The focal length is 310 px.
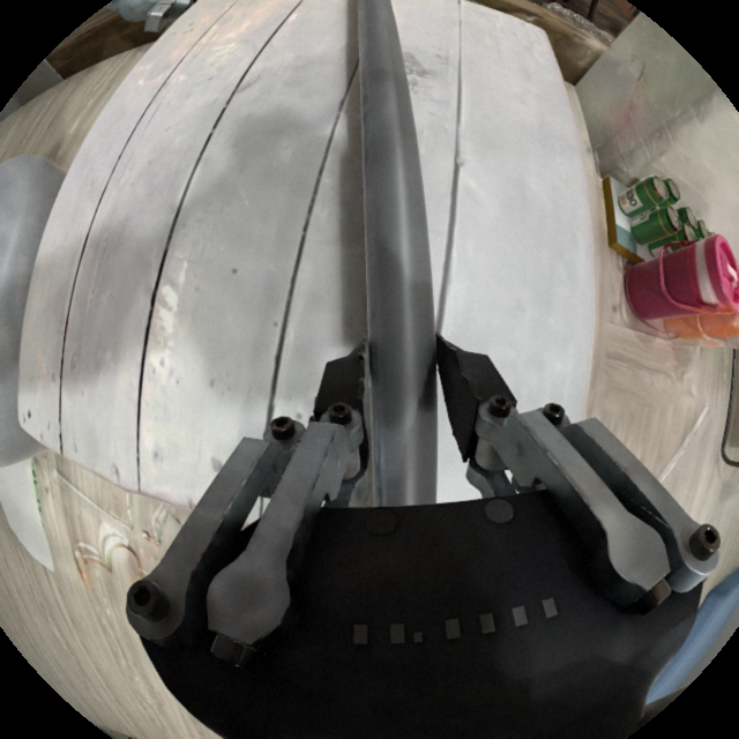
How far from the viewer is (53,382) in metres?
0.155

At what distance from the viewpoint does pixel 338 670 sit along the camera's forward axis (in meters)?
0.024

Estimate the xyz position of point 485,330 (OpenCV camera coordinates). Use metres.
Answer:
(0.068, -0.023, 0.173)

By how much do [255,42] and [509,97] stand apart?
23.8 centimetres

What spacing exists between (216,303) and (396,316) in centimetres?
11.5

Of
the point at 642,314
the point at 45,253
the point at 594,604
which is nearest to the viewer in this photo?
the point at 594,604

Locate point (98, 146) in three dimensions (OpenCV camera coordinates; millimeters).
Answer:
(-249, -205, 151)

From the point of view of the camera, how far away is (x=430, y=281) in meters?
0.115

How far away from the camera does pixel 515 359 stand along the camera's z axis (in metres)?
0.174

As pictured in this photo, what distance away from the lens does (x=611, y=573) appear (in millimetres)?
25

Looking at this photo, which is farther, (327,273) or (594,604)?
(327,273)

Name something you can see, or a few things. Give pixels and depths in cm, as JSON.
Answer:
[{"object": "long gray pipe", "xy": [407, 431], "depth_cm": 11.0}, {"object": "green can", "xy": [642, 226], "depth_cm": 40.5}, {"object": "shallow cardboard tray", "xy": [616, 232], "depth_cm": 44.6}]

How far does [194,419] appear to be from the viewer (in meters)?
0.164

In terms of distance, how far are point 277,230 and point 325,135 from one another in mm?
78

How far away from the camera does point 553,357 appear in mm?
176

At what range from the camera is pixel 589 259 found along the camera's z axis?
177 mm

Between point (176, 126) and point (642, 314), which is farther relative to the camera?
point (642, 314)

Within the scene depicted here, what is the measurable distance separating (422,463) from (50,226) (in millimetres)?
352
